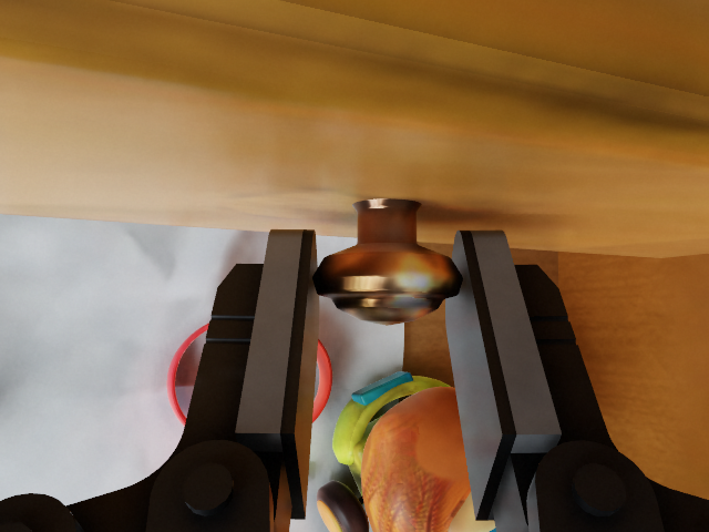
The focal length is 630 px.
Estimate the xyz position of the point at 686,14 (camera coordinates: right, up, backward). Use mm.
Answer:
(33, 25, -62)

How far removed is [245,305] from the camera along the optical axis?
88 millimetres

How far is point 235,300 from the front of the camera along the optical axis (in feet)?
0.292

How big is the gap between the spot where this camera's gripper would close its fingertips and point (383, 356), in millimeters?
209

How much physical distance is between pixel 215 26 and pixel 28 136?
0.028 m

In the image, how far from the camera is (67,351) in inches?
9.29

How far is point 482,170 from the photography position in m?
0.072

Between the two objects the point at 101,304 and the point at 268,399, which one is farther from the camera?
the point at 101,304

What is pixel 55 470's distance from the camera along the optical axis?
0.785 feet

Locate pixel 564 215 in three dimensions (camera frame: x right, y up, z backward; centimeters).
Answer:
(3.4, 0.8, -10.2)

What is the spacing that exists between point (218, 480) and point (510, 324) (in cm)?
4.1

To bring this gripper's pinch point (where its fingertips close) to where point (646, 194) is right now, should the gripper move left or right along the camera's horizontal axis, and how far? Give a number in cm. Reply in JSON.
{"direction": "right", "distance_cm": 3.5}

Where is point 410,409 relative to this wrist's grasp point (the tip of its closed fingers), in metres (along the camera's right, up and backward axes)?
(0.018, -0.054, -0.161)

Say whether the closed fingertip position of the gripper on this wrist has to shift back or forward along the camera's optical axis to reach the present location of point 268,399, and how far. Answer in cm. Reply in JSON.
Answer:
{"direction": "back", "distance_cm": 2.6}

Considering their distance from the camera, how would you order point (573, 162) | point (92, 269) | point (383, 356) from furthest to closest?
point (383, 356), point (92, 269), point (573, 162)

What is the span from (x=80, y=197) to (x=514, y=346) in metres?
0.064

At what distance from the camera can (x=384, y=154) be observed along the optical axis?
6.6 cm

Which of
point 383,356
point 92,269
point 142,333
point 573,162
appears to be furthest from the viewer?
point 383,356

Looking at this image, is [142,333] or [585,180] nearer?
[585,180]

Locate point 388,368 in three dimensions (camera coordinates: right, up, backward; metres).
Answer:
(0.016, -0.050, -0.304)

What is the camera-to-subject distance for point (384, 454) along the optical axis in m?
0.251

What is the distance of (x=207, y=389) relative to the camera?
0.078 m

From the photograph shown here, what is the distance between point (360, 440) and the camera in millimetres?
273

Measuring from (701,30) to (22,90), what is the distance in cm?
6.3

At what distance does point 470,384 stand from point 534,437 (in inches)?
0.72

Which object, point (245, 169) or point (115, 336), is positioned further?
point (115, 336)

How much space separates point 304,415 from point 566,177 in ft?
0.145
